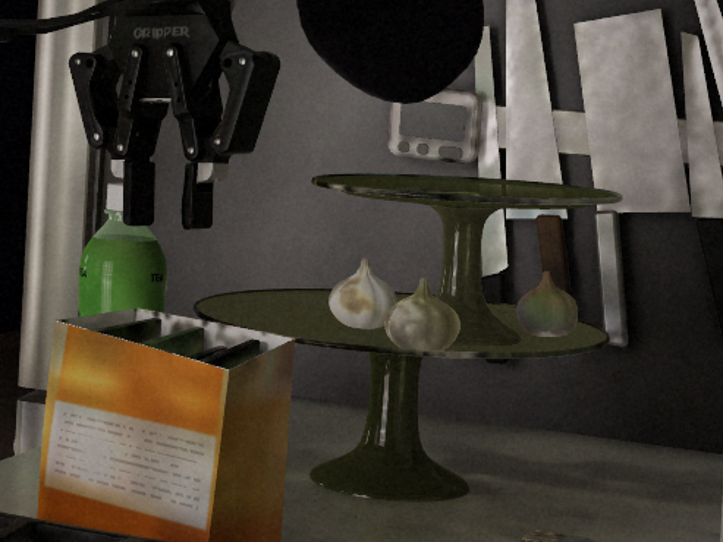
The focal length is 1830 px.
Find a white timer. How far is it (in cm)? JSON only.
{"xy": [442, 125], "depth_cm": 158.2}
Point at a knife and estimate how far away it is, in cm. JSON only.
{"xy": [716, 242], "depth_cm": 149.3}
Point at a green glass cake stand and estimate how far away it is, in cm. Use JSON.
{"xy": [465, 220], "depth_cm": 131.1}
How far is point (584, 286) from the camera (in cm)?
155.5
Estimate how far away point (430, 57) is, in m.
0.94
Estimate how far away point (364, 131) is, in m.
1.64
